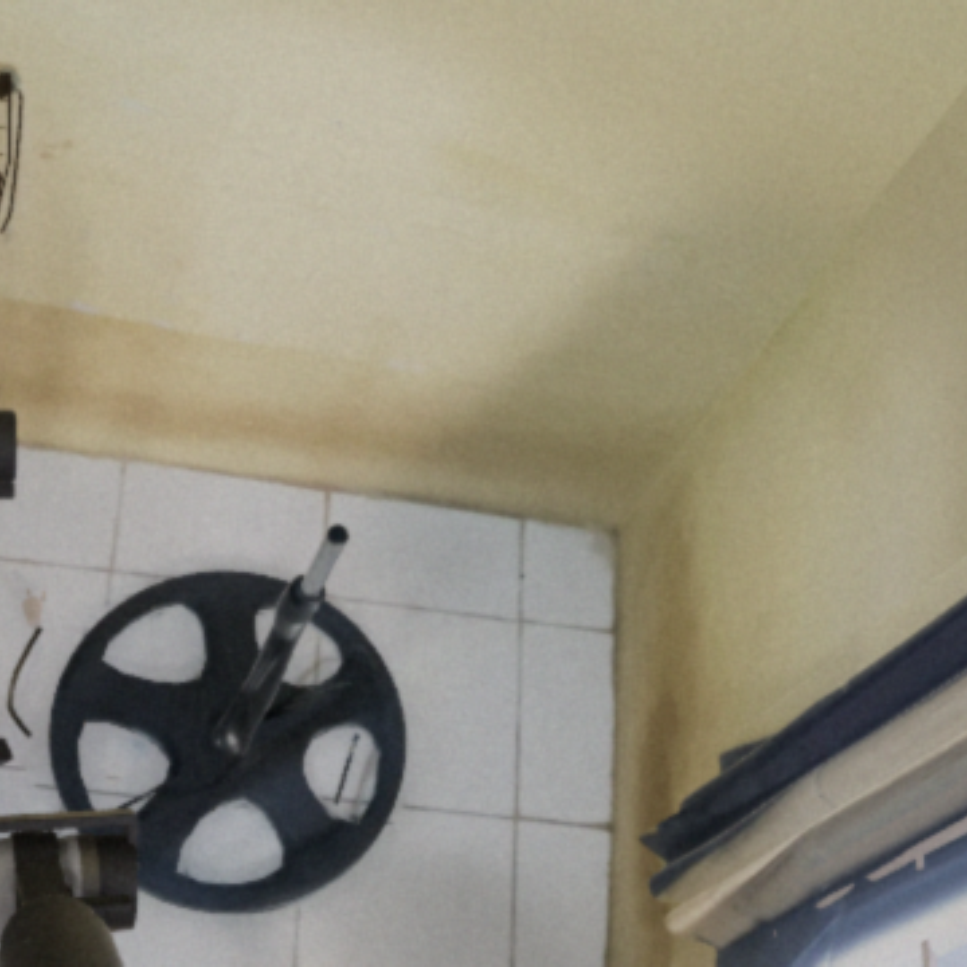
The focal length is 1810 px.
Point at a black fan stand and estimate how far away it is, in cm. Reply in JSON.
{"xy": [232, 710], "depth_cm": 230.0}
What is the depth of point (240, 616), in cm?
254.0
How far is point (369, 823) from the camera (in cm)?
246.0
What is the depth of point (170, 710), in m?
2.45
